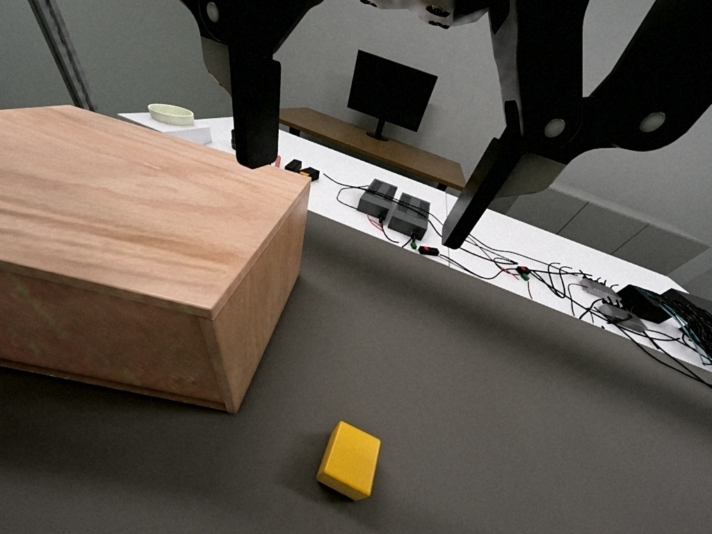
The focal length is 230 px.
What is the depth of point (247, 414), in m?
0.278
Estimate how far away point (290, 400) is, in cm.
30.1
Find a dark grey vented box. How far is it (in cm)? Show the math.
Pixel: (401, 220)
Endpoints: (392, 214), (426, 230)
Apparent size = sqrt((426 - 392)^2 + (230 - 214)^2) = 38 px
Physical size: about 11.7 cm
Depth = focal length * physical size / apparent size = 230 * 11.7 / 38 = 70.8 cm
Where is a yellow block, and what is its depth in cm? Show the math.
Pixel: (356, 462)
Endpoints: (324, 452), (375, 470)
Apparent size = sqrt((375 - 324)^2 + (470 - 452)^2) = 54 px
Physical size: about 5.9 cm
Depth = focal length * physical size / apparent size = 230 * 5.9 / 54 = 25.1 cm
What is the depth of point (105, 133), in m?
0.279
